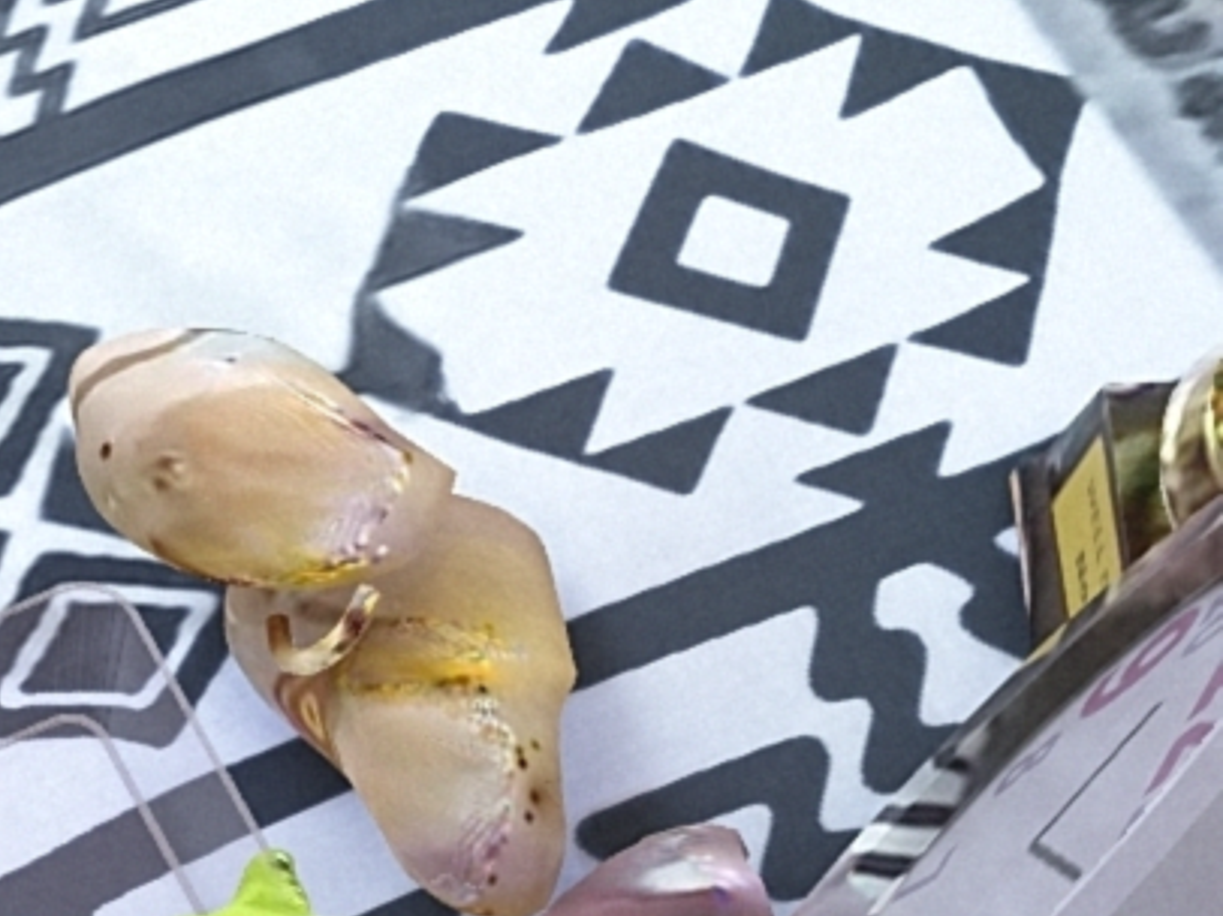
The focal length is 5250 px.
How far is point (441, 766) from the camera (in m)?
1.21
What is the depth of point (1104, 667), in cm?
120.5
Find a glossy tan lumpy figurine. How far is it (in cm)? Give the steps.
Pixel: (341, 589)
Edge pixels: (152, 328), (565, 814)
Size in pixels = √((565 - 152)² + (814 - 328)²) = 638 px
Real size ≈ 14.9 cm
Depth = focal length · real size / size in pixels = 5250 · 14.9 / 638 = 122.6 cm
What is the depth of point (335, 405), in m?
1.21
